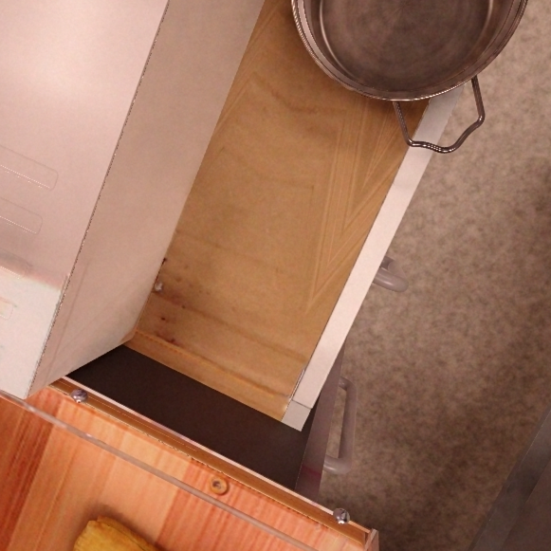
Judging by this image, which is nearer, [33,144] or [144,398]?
[33,144]

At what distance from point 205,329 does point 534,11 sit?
1.976ft

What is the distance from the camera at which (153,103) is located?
21.2cm

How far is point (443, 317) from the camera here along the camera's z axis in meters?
0.724

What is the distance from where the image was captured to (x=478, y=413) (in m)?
0.732

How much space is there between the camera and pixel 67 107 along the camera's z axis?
0.198 meters

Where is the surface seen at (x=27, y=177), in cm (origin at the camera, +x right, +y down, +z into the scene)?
(-9.1, -3.6, 20.4)

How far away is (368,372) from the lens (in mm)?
750

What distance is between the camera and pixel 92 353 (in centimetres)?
26.4

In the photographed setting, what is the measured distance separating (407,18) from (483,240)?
1.592ft

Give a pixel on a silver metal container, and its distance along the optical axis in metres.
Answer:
(456,41), 0.266 metres

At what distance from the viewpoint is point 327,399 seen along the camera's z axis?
391 millimetres

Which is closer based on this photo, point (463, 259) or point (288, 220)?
point (288, 220)

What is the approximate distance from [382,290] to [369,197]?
46.4cm

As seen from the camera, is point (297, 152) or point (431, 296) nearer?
point (297, 152)

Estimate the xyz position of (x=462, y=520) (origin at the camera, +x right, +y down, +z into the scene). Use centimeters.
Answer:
(25.2, 33.1, 75.3)

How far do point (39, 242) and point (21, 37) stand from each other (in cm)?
7.3

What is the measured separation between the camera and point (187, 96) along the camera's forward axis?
9.42 inches
